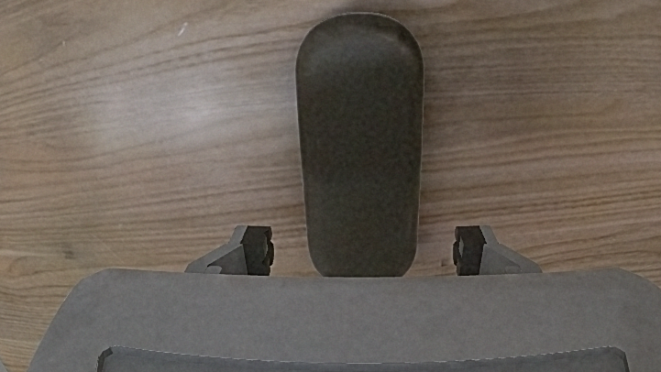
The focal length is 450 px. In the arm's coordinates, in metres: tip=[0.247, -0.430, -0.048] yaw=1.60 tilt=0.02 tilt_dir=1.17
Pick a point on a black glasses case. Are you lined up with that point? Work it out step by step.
Black glasses case: at (374, 229)
Going straight down, the gripper lands at: (361, 190)
Gap right in the image ~ 0.007 m
Gap up in the image ~ -0.023 m
Image right, in the arm's axes = (cos(yaw), sin(yaw)) = (cos(1.60), sin(1.60)) = (-0.029, 1.000)
Image up, in the arm's axes = (-sin(yaw), cos(yaw)) = (-1.000, -0.029)
Move = gap right * image right + gap up * image up = 0.007 * (-0.029, 1.000) + (-0.023) * (-1.000, -0.029) = (0.023, 0.008) m
Target = tip + move = (0.247, -0.430) + (0.023, 0.008) = (0.270, -0.422) m
Distance to move = sqrt(0.023**2 + 0.008**2) = 0.024 m
Lined up (within 0.02 m)? 0.024 >= 0.02, so no
